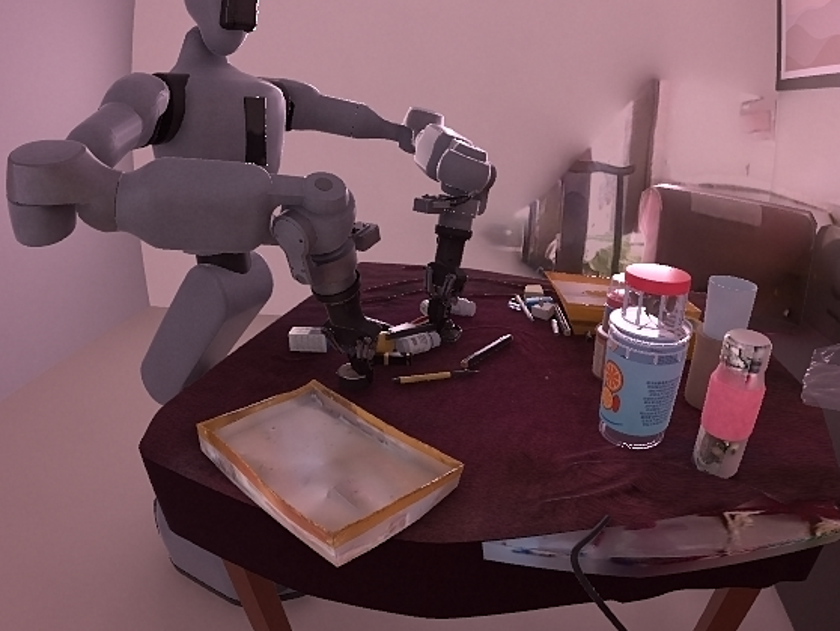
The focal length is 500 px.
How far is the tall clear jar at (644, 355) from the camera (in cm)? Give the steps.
True span ≈ 10.1 cm
Edges: (606, 346), (683, 366)
Span in pixels = sqrt((683 - 606)^2 + (366 - 346)^2) = 80 px
Depth = focal length * true span / span in pixels = 500 * 10.1 / 80 = 63.1 cm
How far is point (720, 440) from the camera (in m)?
0.541
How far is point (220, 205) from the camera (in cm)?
49.1
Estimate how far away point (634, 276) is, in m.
0.576
